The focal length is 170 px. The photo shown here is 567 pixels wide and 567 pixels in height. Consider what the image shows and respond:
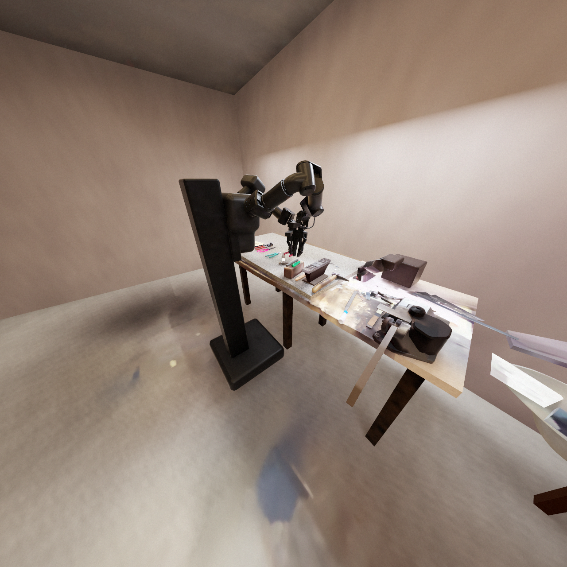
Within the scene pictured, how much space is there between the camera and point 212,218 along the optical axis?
0.952 m

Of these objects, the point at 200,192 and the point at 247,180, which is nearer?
the point at 200,192

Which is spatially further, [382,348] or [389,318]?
[389,318]

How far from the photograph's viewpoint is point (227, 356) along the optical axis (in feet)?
5.049

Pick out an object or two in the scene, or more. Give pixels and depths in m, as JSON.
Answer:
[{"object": "grooved dark anvil", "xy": [317, 270], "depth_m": 1.132}, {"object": "dark machine", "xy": [409, 334], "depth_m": 0.699}]

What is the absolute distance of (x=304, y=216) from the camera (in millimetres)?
1021

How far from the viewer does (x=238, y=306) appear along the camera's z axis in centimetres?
131.8

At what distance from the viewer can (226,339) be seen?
1.399 meters

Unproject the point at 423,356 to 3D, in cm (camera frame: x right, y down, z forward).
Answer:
(55.7, 29.0, 66.3)

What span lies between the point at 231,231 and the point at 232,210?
12.9cm

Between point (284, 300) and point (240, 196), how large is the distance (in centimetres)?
92.1

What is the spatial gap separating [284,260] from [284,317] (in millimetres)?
583

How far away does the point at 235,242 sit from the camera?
1072mm

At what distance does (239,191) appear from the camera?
3.428ft

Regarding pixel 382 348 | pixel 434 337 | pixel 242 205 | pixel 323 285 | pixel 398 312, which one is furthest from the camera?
pixel 323 285

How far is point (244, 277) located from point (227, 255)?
1241mm

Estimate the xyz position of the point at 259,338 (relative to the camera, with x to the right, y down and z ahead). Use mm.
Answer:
(-248, 567, 1712)

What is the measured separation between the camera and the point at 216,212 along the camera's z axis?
0.952 meters
